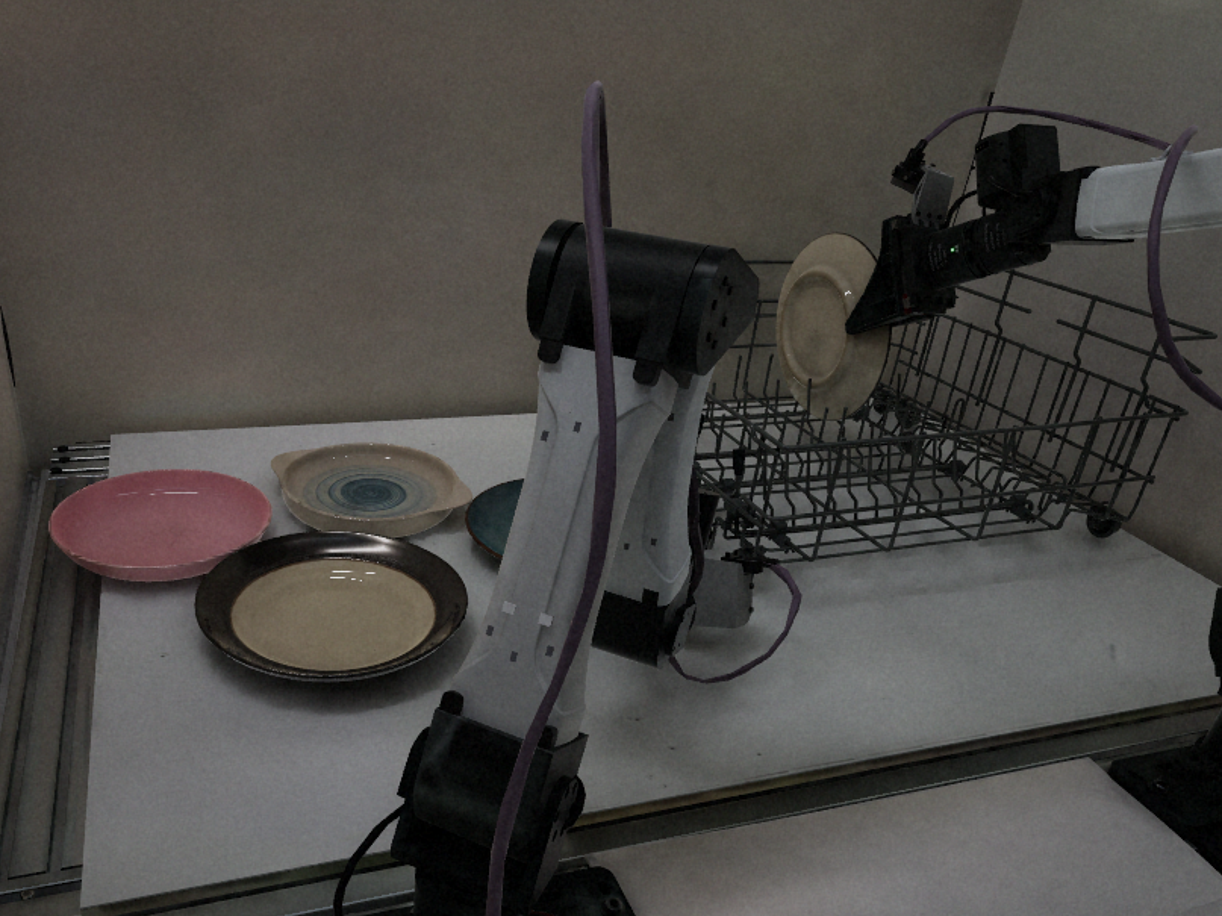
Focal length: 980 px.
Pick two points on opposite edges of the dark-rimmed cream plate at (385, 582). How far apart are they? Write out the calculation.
Physical size ≈ 22.3 cm
Opposite edges: (194, 606), (467, 606)
Size in the image = 467 − 194 = 273 px
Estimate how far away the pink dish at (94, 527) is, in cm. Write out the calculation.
Physical size ≈ 19.7 cm
Opposite edges: (48, 525), (269, 525)
Size in the image = 269 − 48 = 221 px
Distance = focal length × physical size / size in the image = 980 × 19.7 / 221 = 87.4 cm
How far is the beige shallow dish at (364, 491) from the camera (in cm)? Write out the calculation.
Physical size ≈ 20.3 cm
Opposite edges: (278, 481), (472, 496)
Size in the image = √((472 − 278)² + (496 − 481)²) = 195 px
Distance = focal length × physical size / size in the image = 980 × 20.3 / 195 = 102.0 cm
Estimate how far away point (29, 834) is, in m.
0.632
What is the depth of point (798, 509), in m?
1.117
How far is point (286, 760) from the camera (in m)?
0.696
